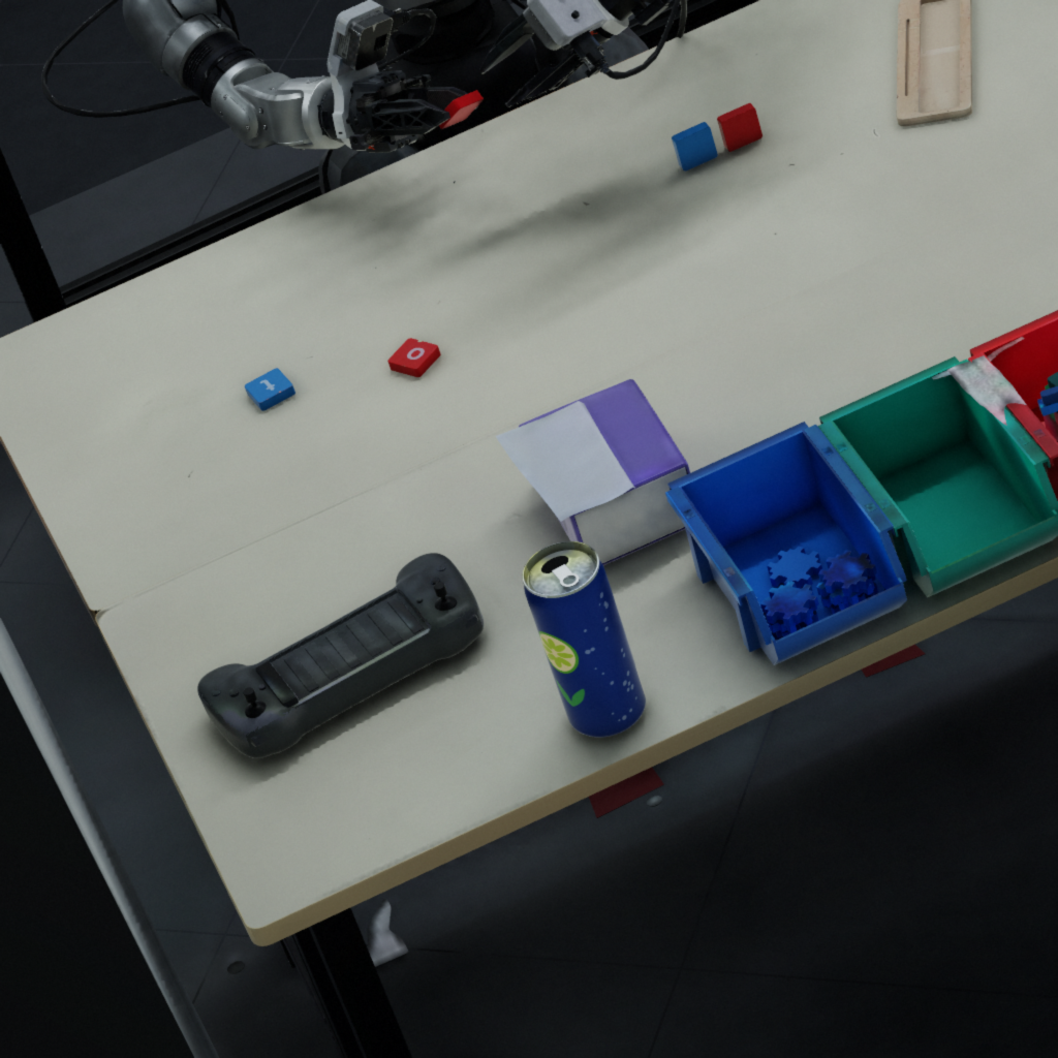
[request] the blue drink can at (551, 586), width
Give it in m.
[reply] approximately 0.06m
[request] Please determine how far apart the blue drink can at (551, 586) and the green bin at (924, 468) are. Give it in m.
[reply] approximately 0.36m
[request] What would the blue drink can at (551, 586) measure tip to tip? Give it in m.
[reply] approximately 0.15m
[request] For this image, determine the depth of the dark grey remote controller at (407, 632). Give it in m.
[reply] approximately 2.95m
